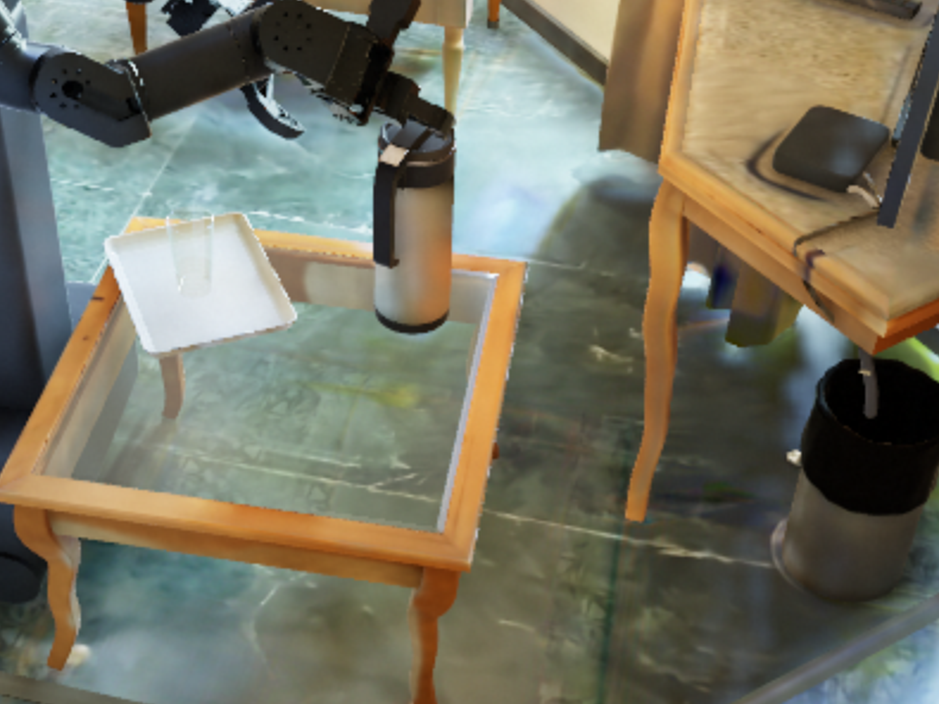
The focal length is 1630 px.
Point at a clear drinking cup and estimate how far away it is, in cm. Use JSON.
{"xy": [198, 250], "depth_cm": 227.2}
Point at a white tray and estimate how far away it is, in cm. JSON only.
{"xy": [160, 322], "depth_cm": 229.6}
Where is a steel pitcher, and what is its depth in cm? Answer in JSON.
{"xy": [407, 208], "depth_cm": 213.7}
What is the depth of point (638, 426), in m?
2.677
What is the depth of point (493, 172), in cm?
323.7
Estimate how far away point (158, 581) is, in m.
2.428
